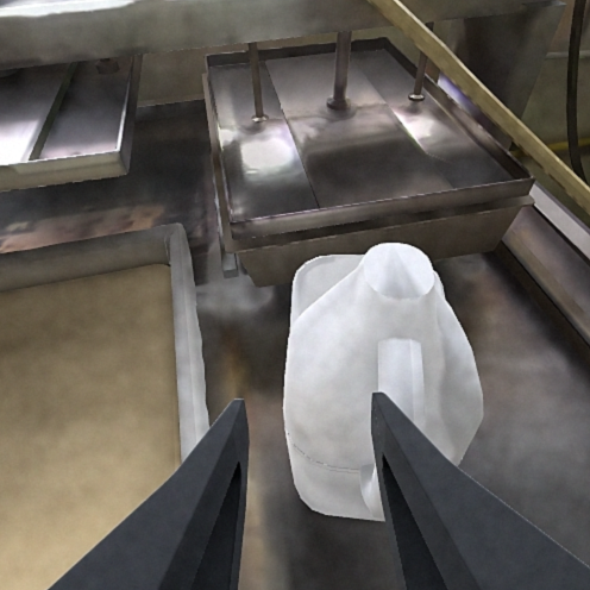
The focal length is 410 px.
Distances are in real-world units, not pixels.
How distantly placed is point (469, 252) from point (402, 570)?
50.9 centimetres

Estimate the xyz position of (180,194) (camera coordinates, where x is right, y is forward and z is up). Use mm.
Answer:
(-185, 649, 164)

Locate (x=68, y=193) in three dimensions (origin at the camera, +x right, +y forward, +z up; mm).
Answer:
(-371, 663, 169)

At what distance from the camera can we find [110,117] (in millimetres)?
418

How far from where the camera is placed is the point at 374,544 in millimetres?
343

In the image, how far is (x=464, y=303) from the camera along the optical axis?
0.489 metres

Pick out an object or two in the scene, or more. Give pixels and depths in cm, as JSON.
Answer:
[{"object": "steel press plate", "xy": [336, 101], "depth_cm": 57.2}, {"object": "yellow hose", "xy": [529, 145], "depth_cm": 43.1}]

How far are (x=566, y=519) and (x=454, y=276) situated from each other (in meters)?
0.272

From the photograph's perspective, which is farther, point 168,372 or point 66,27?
point 66,27

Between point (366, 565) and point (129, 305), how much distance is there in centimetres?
31.2

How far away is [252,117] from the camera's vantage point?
0.576 meters

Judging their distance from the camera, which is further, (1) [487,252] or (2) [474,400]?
(1) [487,252]

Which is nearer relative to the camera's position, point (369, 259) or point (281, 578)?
point (369, 259)

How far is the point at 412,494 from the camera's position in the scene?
0.074 m

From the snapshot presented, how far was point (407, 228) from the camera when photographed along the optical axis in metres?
0.461

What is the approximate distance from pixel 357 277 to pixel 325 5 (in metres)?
0.387

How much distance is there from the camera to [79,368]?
36.9cm

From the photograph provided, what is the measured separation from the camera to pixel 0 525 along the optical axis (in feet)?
0.968
